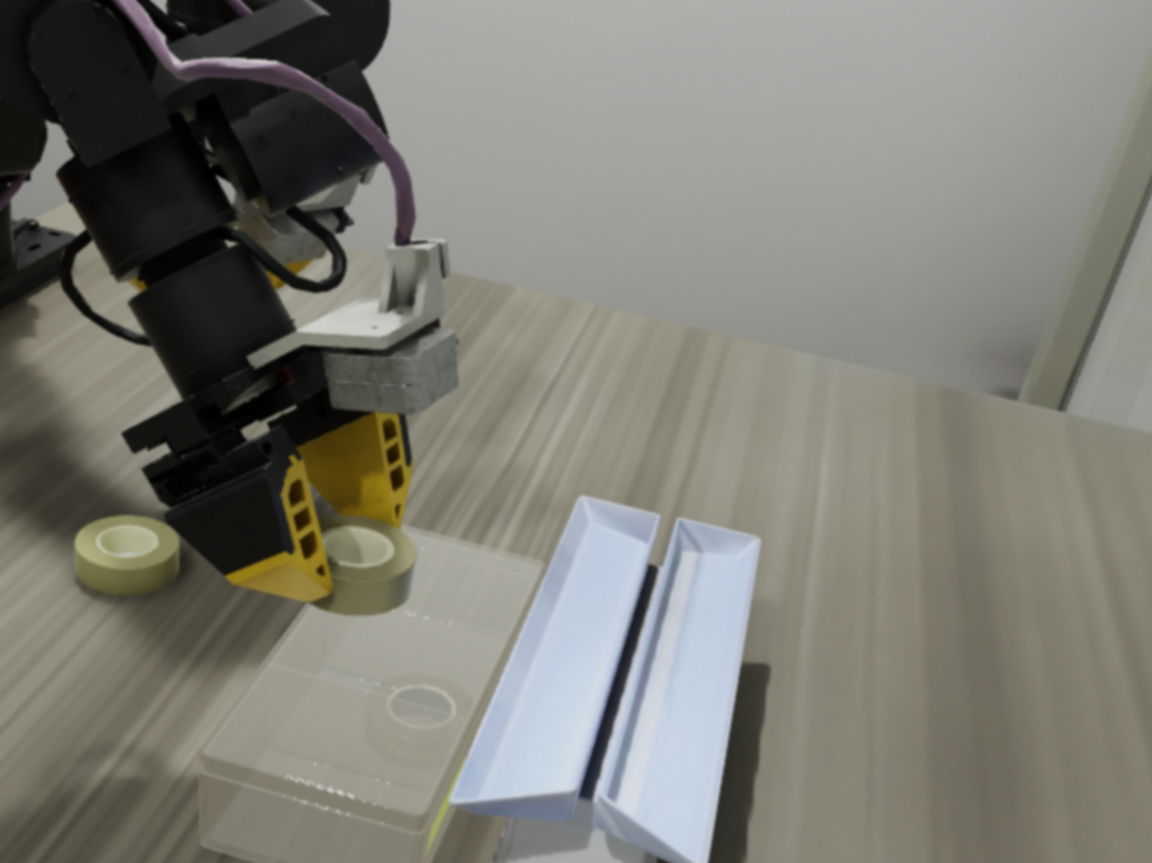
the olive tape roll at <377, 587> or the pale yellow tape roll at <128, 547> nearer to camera the olive tape roll
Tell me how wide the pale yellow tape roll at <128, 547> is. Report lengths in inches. ~2.1in
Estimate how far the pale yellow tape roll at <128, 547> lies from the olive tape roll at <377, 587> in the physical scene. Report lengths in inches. ~9.7in
